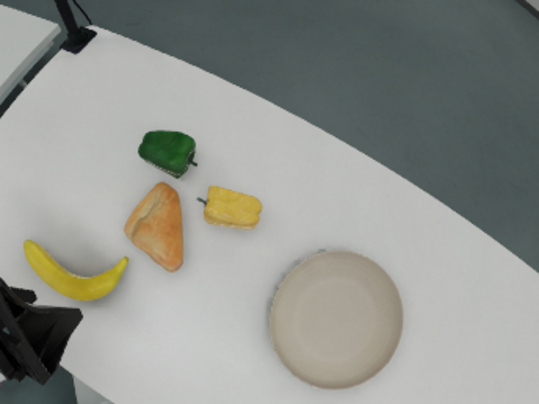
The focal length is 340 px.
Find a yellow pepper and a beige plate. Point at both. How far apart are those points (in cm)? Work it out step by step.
Yellow pepper: pixel (246, 216), depth ≈ 50.0 cm
Beige plate: pixel (321, 321), depth ≈ 50.8 cm
Difference in the image plane ≈ 20.6 cm
Depth difference = 50.8 − 50.0 = 0.8 cm
Straight-line distance = √(difference in the image plane² + depth difference²) = √(20.6² + 0.8²) = 20.6 cm
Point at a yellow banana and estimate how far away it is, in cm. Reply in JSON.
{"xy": [43, 270], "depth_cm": 45.4}
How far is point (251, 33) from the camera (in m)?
1.69
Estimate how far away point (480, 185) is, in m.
1.58
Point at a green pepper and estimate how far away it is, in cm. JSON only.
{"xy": [177, 157], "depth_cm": 49.9}
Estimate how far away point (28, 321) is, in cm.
21.5
